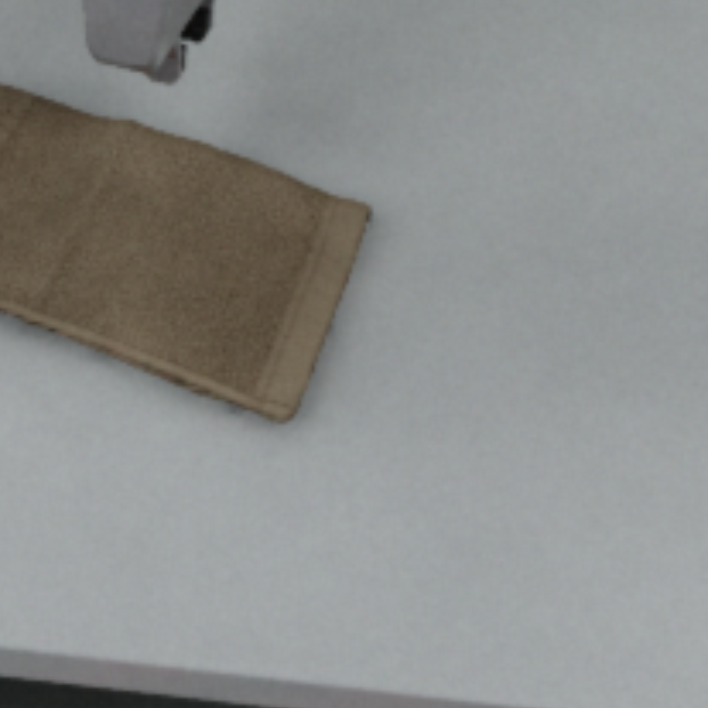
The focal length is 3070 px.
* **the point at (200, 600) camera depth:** 143 cm
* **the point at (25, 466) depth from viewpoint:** 149 cm
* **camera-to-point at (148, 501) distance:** 148 cm
